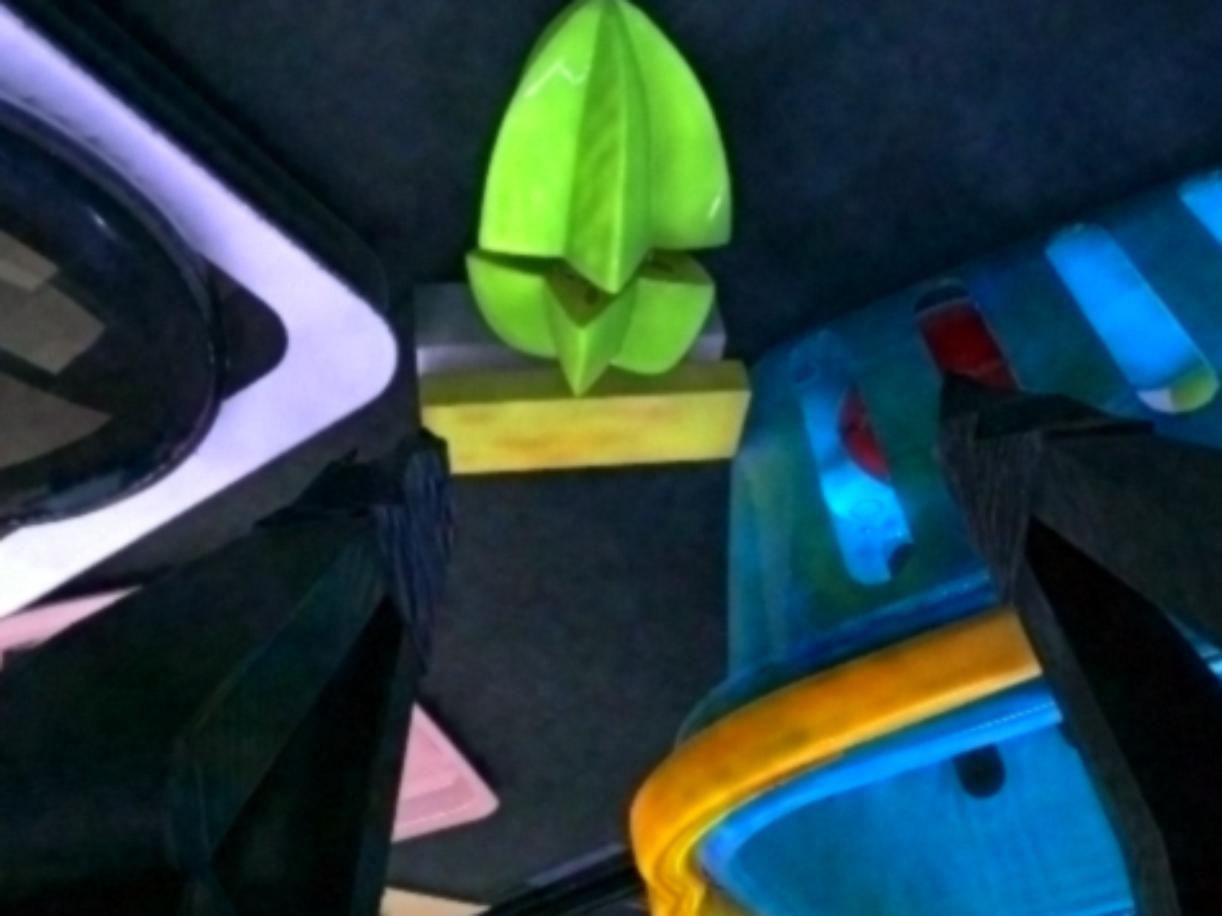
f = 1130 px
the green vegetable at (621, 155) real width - 44mm
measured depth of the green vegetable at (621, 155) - 197mm
